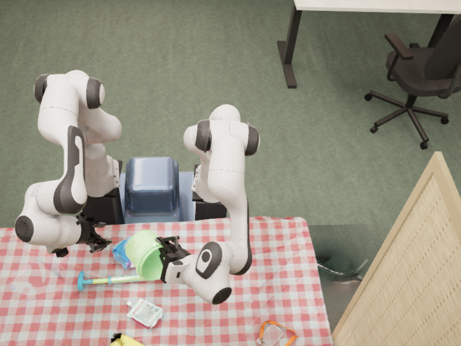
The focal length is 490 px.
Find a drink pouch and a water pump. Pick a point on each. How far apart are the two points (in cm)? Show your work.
Drink pouch: pixel (144, 309), depth ≈ 177.3 cm
Water pump: pixel (120, 279), depth ≈ 185.0 cm
Difference across the image ≈ 14.0 cm
Depth difference = 185.0 - 177.3 = 7.7 cm
Distance = √(difference across the image² + depth difference²) = √(14.0² + 7.7²) = 16.0 cm
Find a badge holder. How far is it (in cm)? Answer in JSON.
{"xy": [269, 336], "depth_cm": 177.4}
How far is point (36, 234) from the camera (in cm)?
130.9
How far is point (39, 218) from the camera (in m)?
1.329
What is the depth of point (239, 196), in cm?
149.5
